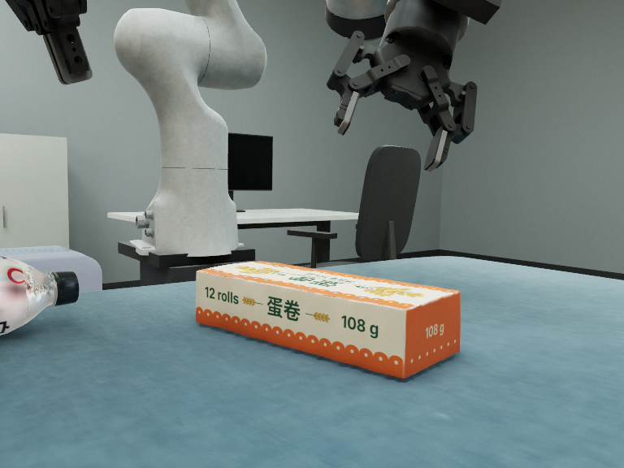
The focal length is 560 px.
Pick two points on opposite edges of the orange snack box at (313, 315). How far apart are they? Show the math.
True size ≈ 23.5 cm
Edges: (195, 298), (460, 338)
Apparent size = √((460 − 195)² + (338 − 298)²) = 268 px
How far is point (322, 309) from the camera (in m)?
0.42
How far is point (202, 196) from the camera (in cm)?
89.0
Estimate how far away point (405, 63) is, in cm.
53.4
